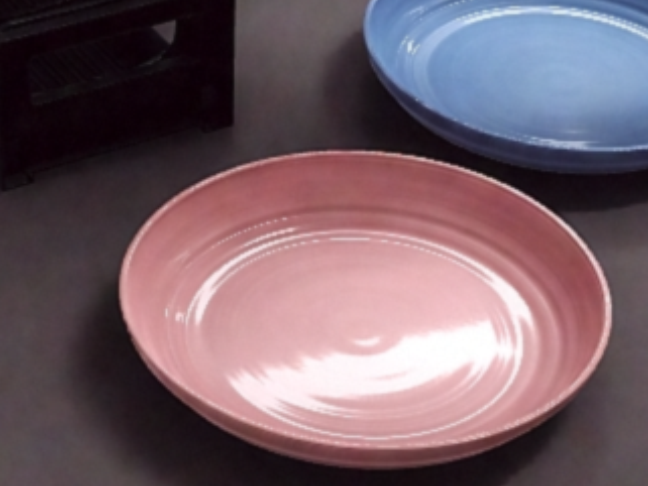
Prompt: The pink plate at pixel 350,303 to the blue plate at pixel 568,23, how far?
Response: 270 mm

Prompt: How much farther into the scene does the blue plate at pixel 568,23 lie than the pink plate at pixel 350,303?
Response: 201 mm

Prompt: Along the viewing direction, how far away is the surface at 330,200?
Response: 932 mm

